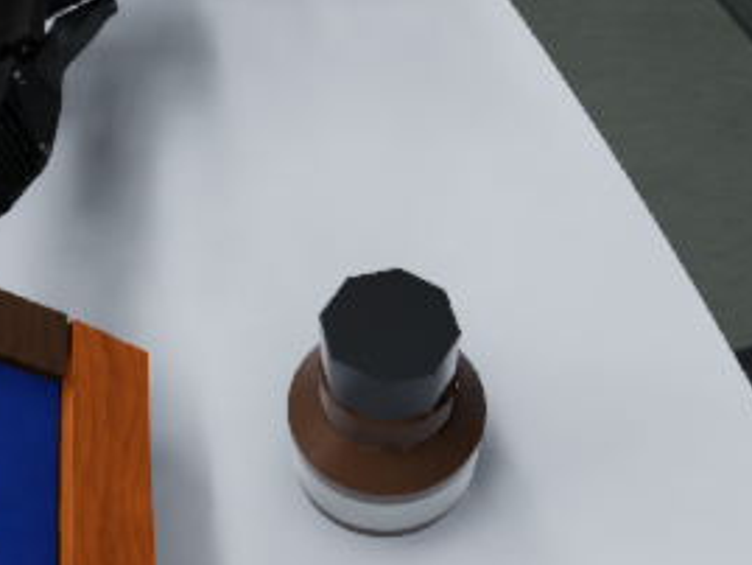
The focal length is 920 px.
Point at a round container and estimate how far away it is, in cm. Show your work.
Location: (353, 474)
Edges: (290, 435), (480, 447)
Span in pixels = sqrt((480 - 290)**2 + (447 - 435)**2) = 190 px
Real span ~ 4.8 cm
Depth = focal length * real span / span in pixels = 920 * 4.8 / 190 = 23.2 cm
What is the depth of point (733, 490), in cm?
26.3
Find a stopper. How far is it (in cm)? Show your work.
Location: (376, 325)
Edges: (376, 271), (405, 416)
Span in pixels = sqrt((405 - 376)**2 + (416 - 271)**2) = 148 px
Real span ~ 3.4 cm
Depth = focal length * real span / span in pixels = 920 * 3.4 / 148 = 21.1 cm
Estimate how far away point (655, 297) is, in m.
0.296
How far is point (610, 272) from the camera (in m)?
0.300
